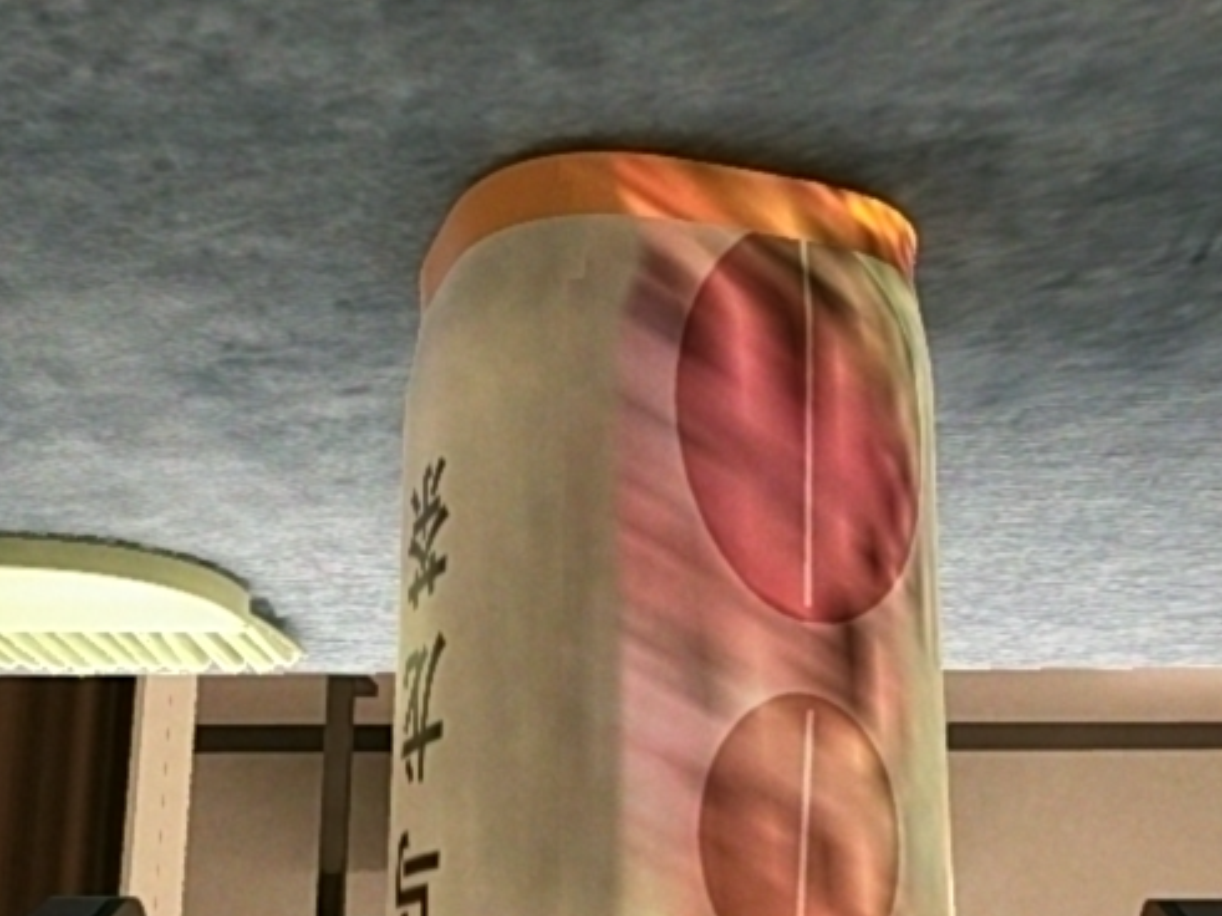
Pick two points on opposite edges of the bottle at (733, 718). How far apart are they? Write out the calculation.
Real size ≈ 6.6 cm
Edge pixels: (395, 718), (945, 718)
Size in pixels = 945 - 395 = 550 px
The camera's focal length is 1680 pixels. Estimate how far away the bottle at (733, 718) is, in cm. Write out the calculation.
Depth = focal length × real size / size in pixels = 1680 × 6.6 / 550 = 20.2 cm
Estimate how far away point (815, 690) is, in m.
0.19
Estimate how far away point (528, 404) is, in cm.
18.9
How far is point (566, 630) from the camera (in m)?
0.18
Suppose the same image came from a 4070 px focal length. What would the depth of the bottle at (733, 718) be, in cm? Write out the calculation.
Depth = focal length × real size / size in pixels = 4070 × 6.6 / 550 = 48.8 cm
